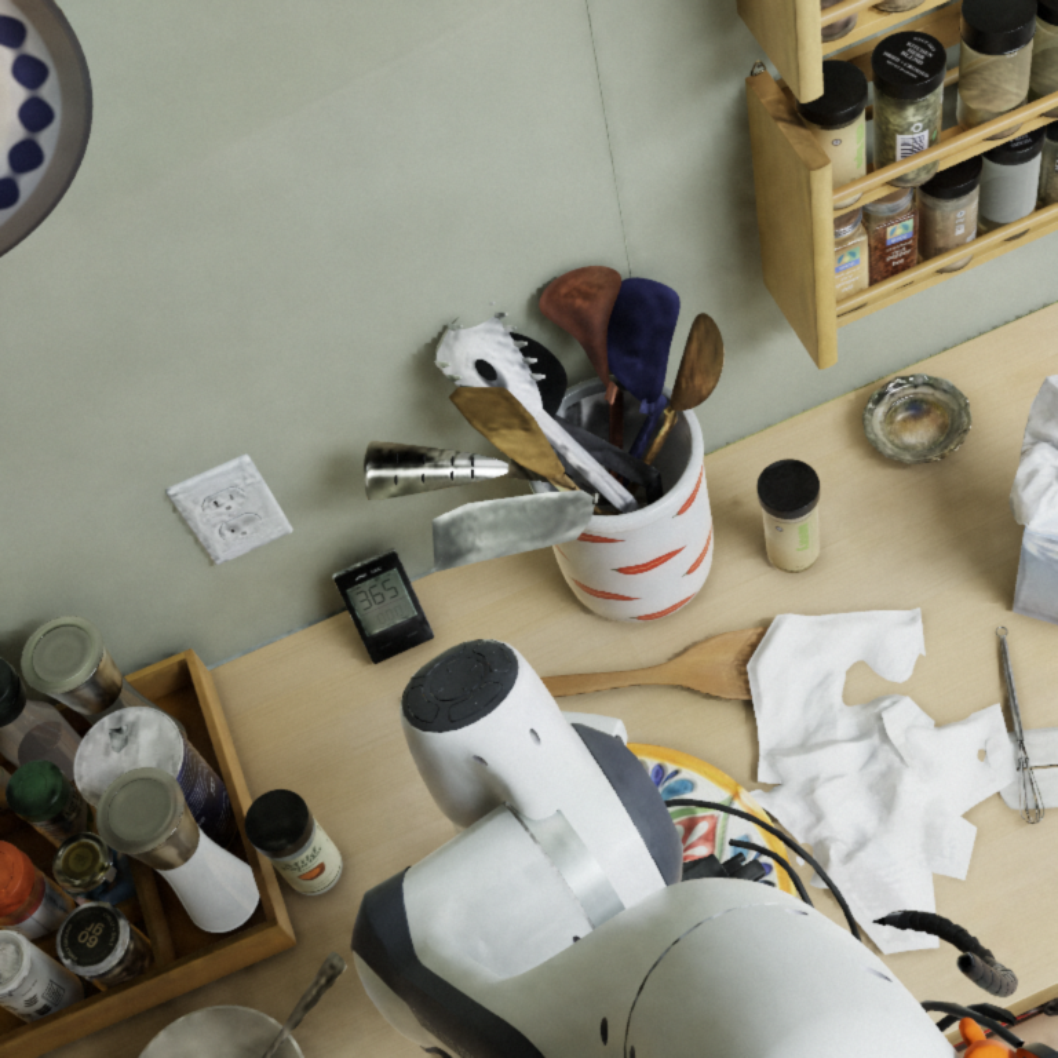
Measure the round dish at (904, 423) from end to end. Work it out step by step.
Real size ~ 9.1 cm
Opposite edges: (863, 427), (971, 410)
Size in pixels = sqrt((971 - 863)**2 + (427 - 410)**2) = 109 px
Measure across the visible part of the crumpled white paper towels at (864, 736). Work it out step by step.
Real size ~ 24.0 cm
Opposite edges: (771, 625), (969, 861)
Size in pixels = sqrt((969 - 771)**2 + (861 - 625)**2) = 308 px
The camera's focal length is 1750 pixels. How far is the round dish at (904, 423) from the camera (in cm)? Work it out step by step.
Depth = focal length * real size / size in pixels = 1750 * 9.1 / 109 = 146.1 cm
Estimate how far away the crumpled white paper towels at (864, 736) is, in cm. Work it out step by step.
Depth = focal length * real size / size in pixels = 1750 * 24.0 / 308 = 136.4 cm
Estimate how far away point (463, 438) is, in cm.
140.8
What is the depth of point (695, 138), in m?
1.229
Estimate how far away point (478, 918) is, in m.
0.882
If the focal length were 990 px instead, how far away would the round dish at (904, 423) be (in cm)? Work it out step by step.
Depth = focal length * real size / size in pixels = 990 * 9.1 / 109 = 82.7 cm
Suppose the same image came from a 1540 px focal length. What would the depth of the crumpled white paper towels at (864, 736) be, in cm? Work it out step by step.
Depth = focal length * real size / size in pixels = 1540 * 24.0 / 308 = 120.0 cm
